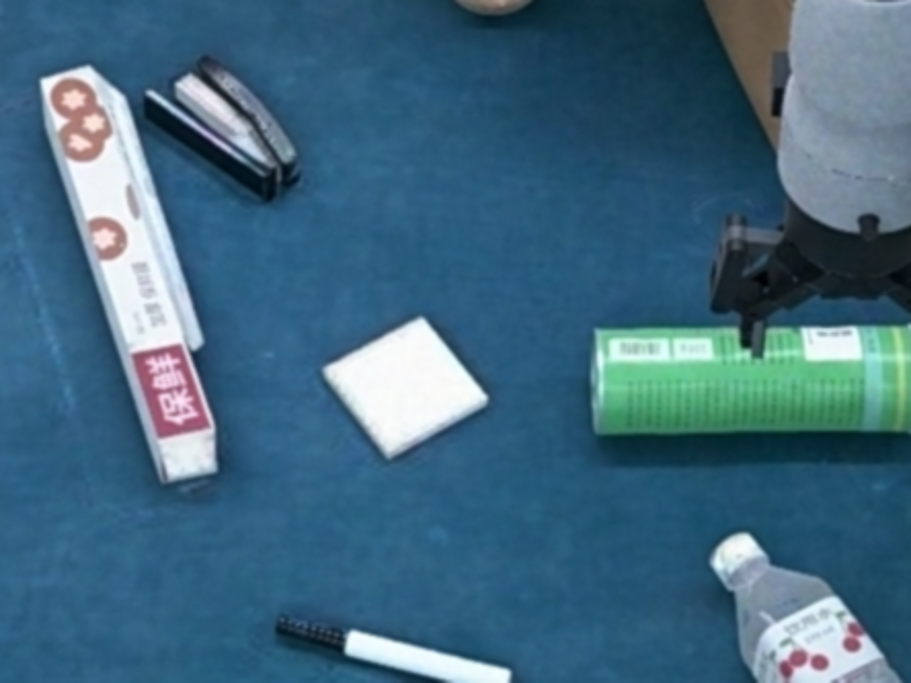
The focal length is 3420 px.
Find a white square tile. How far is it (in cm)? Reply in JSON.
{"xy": [403, 396], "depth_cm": 223.2}
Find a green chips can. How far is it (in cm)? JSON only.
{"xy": [682, 386], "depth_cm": 217.0}
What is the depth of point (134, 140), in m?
2.359
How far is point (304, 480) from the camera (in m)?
2.201
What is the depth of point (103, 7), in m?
2.469
